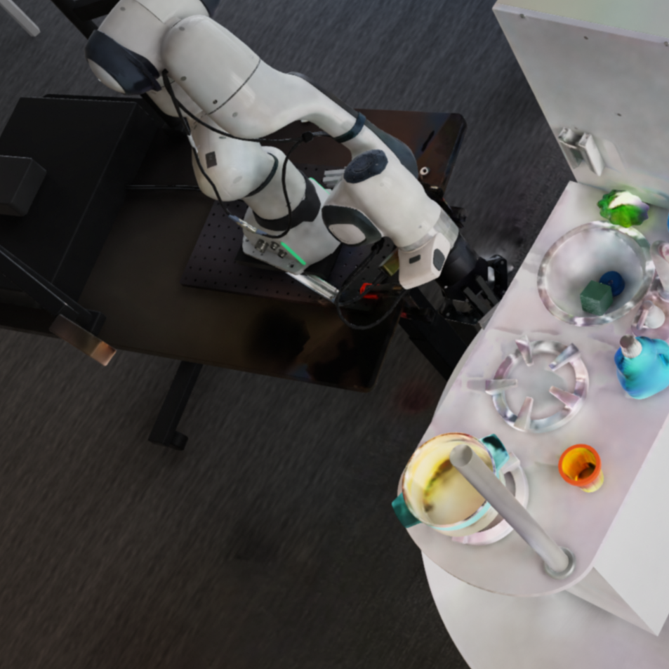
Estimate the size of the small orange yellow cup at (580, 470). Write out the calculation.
Actual span ≈ 5.3 cm
Endpoints: (573, 485), (592, 447)
Span in the image = √((592 - 573)² + (485 - 447)²) = 42 px
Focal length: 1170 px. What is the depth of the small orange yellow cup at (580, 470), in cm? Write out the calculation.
Distance = focal length × actual span / span in the image = 1170 × 5.3 / 42 = 147.6 cm
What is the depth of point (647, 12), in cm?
131.0
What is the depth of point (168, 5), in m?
1.631
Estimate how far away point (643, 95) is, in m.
1.400
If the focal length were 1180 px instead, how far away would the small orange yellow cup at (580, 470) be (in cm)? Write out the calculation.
Distance = focal length × actual span / span in the image = 1180 × 5.3 / 42 = 148.9 cm
